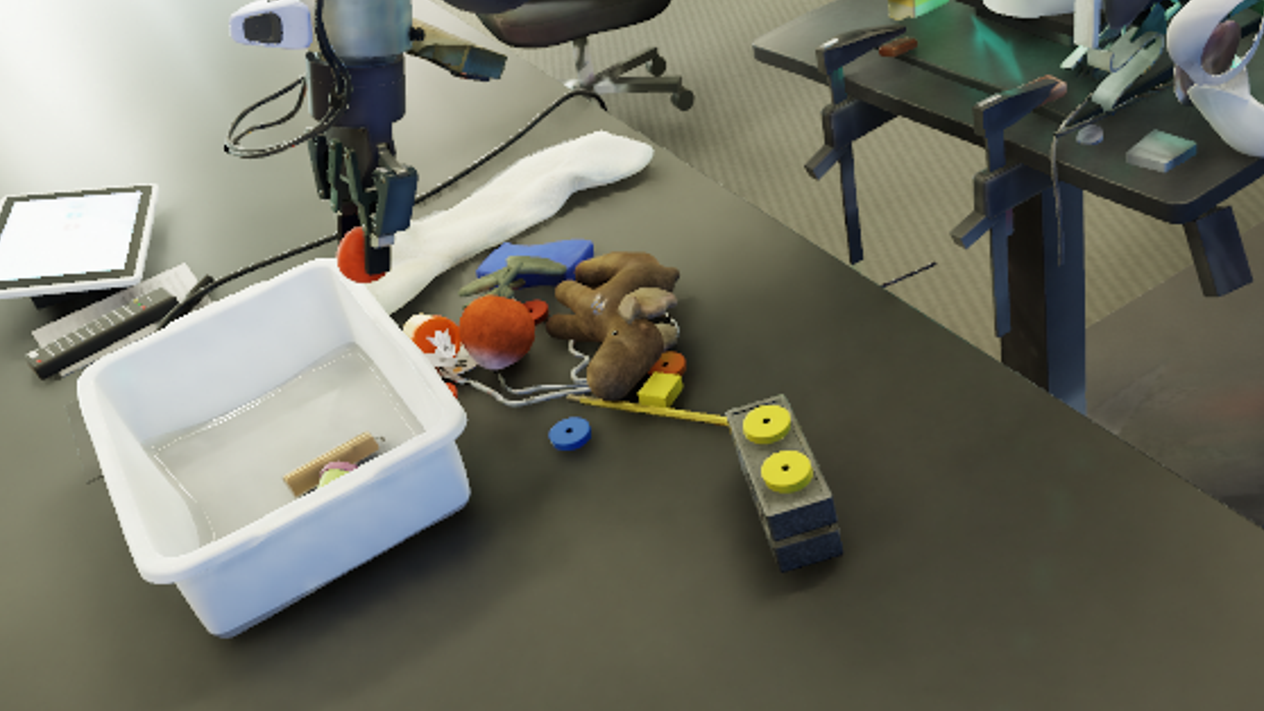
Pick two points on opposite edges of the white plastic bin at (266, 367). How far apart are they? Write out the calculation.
True size ~ 26.7 cm
Edge pixels: (120, 520), (432, 364)
Apparent size = sqrt((432 - 120)**2 + (520 - 364)**2) = 349 px
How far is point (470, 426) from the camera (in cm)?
110.6
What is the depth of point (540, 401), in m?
1.112
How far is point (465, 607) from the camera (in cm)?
92.7
